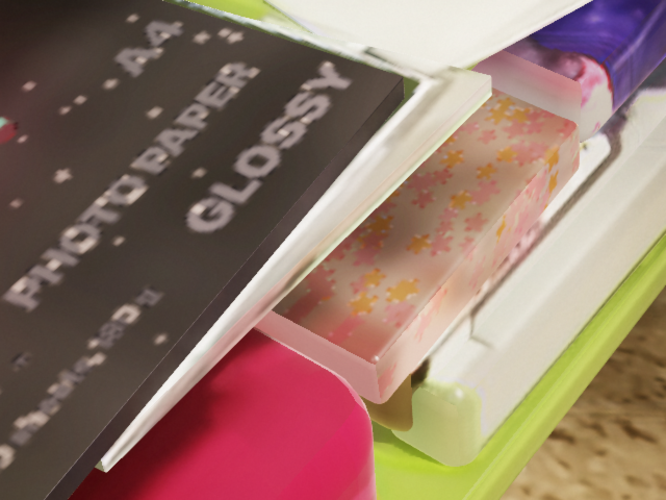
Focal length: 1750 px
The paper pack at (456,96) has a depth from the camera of 25 in.
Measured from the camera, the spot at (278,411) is 33 in away.
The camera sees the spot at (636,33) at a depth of 38 in.
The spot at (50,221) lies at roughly 23 in from the camera.
